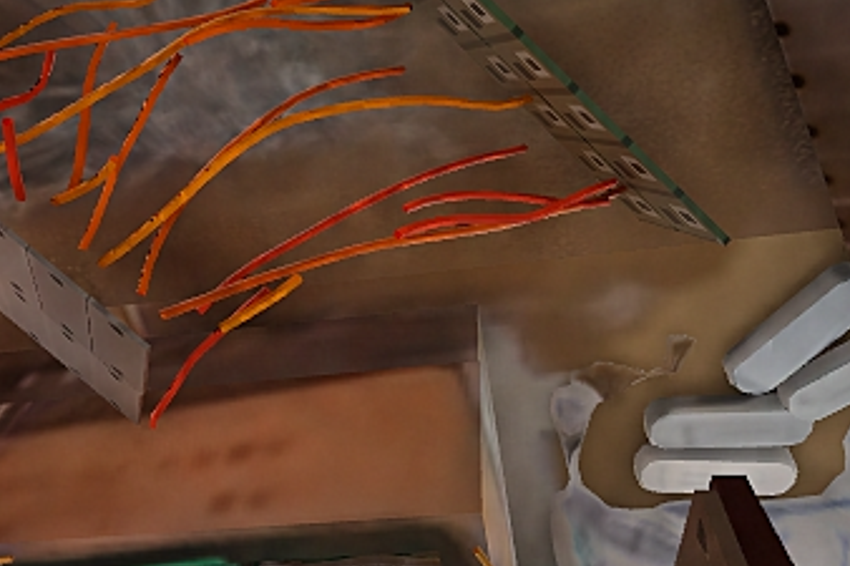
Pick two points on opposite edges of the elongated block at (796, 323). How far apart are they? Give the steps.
Physical span: about 2.0 cm
Endpoints: (782, 305), (820, 352)
Span in pixels = sqrt((820 - 782)^2 + (352 - 305)^2) = 60 px
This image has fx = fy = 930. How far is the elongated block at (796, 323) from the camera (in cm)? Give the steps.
Depth = focal length * physical span / span in pixels = 930 * 2.0 / 60 = 31.0 cm
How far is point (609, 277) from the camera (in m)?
0.31
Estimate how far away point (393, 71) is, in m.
0.25
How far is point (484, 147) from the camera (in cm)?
29.3
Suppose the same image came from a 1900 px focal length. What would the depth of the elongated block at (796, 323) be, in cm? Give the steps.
Depth = focal length * physical span / span in pixels = 1900 * 2.0 / 60 = 63.3 cm
